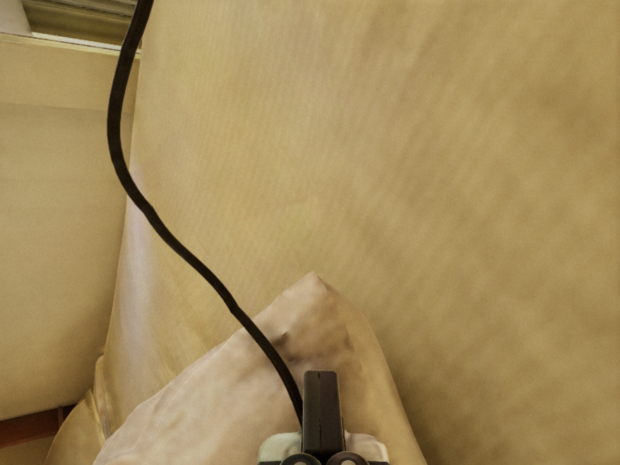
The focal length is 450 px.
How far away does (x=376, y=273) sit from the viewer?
0.791 feet

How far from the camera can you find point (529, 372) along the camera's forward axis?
0.169 metres

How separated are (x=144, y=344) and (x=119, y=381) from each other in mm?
339

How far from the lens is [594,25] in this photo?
5.40 inches

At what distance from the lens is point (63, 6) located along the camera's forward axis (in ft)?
2.505

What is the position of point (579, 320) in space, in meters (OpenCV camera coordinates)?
(0.090, 0.029, 0.151)

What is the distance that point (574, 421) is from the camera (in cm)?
15.7

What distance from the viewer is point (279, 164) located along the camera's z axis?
337 millimetres

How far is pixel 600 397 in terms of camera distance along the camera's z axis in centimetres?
14.8

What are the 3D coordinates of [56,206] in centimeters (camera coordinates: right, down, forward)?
(-57.1, -5.9, 101.5)

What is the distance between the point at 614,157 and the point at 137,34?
0.146 m

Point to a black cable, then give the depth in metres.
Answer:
(134, 28), 0.128 metres

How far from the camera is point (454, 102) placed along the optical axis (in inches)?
7.29

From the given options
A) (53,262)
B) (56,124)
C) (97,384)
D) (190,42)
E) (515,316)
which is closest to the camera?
(515,316)

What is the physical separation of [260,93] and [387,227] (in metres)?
0.184

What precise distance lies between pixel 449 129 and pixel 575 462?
5.19 inches

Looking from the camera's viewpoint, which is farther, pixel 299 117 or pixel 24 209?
pixel 24 209

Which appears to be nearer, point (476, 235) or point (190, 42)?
point (476, 235)
